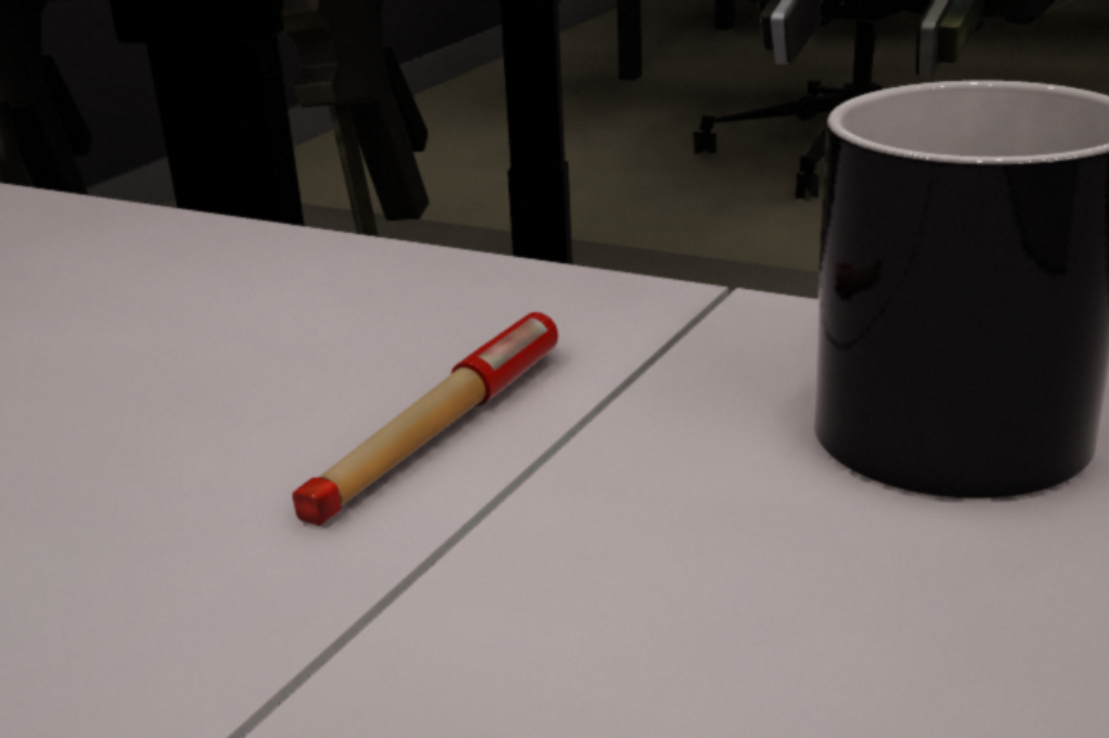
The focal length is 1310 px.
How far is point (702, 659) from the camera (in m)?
0.314
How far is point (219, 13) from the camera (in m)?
0.777
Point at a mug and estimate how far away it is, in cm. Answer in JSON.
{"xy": [1037, 182], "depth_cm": 32.3}
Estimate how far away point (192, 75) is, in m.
0.809
